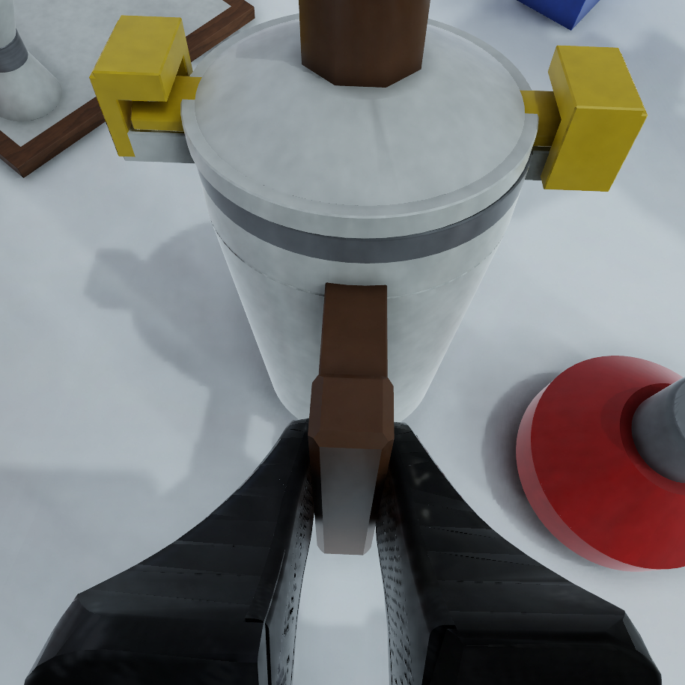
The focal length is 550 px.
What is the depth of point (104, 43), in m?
0.26
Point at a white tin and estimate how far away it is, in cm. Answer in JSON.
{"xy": [305, 296], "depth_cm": 11.3}
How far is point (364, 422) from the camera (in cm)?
8.9
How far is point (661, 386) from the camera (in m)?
0.17
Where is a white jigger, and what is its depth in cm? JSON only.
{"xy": [19, 99], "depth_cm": 22.9}
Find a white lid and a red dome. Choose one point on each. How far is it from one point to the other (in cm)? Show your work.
White lid: pixel (346, 107), depth ≈ 9.6 cm
Red dome: pixel (598, 486), depth ≈ 16.3 cm
Gap across the image ≈ 10.8 cm
Depth gap = 16.3 - 9.6 = 6.7 cm
Straight-line distance = √(gap across the image² + depth gap²) = √(10.8² + 6.7²) = 12.7 cm
